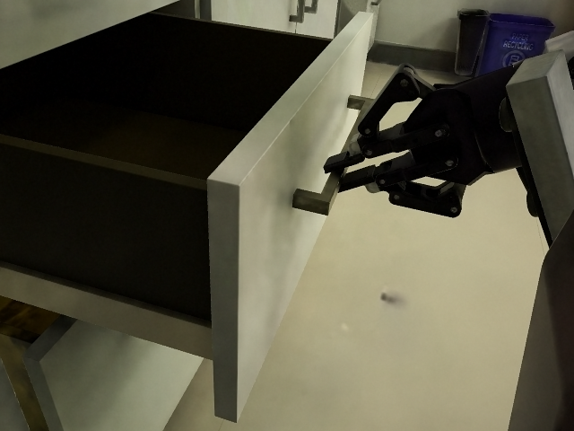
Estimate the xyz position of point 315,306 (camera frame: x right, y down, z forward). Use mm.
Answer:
(63, 202, 1085)

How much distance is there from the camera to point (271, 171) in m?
0.311

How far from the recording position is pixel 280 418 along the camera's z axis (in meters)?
0.855

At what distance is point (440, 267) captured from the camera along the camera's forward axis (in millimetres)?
1229

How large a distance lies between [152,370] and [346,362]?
1.453 feet

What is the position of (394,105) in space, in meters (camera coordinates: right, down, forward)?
(0.463, -0.475, 2.110)

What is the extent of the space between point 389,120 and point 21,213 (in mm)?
1757

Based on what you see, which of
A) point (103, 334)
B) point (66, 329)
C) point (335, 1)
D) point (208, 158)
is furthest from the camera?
point (335, 1)

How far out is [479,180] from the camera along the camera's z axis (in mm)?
1611

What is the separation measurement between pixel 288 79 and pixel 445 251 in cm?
80.4

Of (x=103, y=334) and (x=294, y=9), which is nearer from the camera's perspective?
(x=103, y=334)

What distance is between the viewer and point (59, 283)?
392 mm

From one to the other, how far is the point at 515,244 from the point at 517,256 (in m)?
0.053

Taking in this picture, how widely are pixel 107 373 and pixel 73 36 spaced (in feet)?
1.135

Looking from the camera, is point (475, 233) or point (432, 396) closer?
point (432, 396)

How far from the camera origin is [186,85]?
70.2 centimetres

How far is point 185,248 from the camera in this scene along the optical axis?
337mm

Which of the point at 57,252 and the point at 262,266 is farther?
the point at 57,252

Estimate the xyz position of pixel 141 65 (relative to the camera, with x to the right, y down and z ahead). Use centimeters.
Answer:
(-21.1, -21.6, 70.6)

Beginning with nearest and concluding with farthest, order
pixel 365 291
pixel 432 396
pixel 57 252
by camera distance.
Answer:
pixel 57 252 → pixel 432 396 → pixel 365 291

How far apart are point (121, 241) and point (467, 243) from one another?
1.142m

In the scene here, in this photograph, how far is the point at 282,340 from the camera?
39.33 inches

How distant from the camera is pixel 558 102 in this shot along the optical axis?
257 mm
